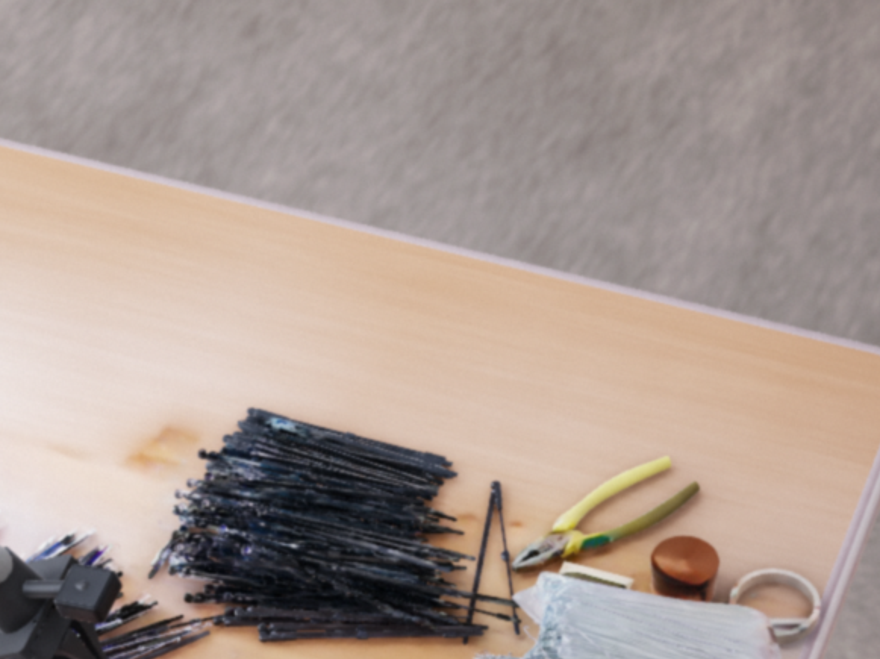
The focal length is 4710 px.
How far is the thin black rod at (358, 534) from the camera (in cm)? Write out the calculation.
True size ≈ 18.9 cm
Edges: (257, 511), (470, 560)
Size in the image = √((470 - 257)² + (560 - 511)²) = 219 px
Distance from the camera = focal length · true size / size in the image = 4710 · 18.9 / 219 = 406.5 cm
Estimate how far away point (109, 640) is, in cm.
406.1
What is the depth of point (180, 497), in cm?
412.8
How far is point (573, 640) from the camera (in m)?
3.94
